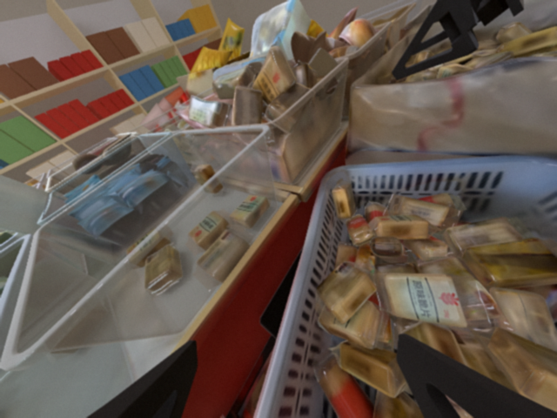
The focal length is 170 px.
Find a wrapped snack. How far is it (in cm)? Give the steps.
Pixel: (454, 300)
Edges: (433, 322), (438, 273)
Span in pixels = sqrt((438 - 433)^2 + (322 - 273)^2) = 49 px
True span: about 5.3 cm
Distance from the camera = focal length * true span / span in pixels = 170 * 5.3 / 49 = 18.4 cm
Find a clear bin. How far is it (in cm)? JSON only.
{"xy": [302, 140], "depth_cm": 30.5}
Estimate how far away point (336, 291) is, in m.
0.226
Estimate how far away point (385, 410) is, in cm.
17.2
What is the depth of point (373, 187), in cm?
35.4
